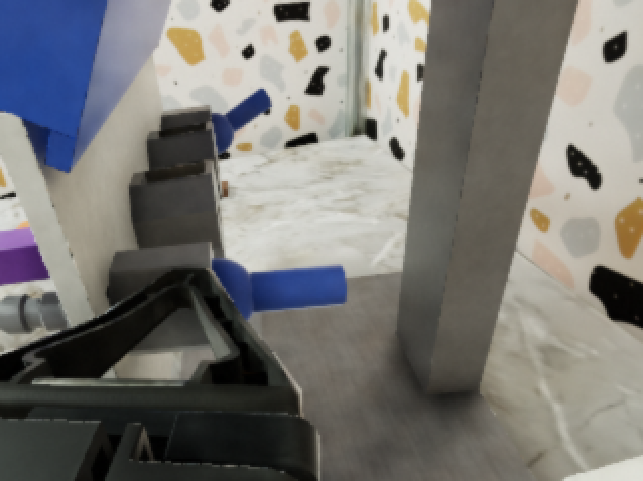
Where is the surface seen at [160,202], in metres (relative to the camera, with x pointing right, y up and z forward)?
(-0.069, 0.013, 0.194)

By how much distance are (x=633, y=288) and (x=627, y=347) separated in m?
0.060

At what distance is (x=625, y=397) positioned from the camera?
328 mm

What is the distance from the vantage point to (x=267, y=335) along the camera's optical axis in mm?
348

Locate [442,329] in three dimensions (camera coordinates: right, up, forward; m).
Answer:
(0.057, -0.052, 0.277)

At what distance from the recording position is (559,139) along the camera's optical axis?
1.565ft

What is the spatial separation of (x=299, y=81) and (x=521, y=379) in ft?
2.033

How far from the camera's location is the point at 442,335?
279 mm

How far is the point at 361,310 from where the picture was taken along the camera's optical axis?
375mm

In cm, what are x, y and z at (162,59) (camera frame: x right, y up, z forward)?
(-25.8, 26.2, 76.0)

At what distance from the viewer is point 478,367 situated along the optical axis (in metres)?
0.295

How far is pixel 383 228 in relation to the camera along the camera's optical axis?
1.773ft

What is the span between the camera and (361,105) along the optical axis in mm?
855

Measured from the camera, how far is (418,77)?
689 millimetres
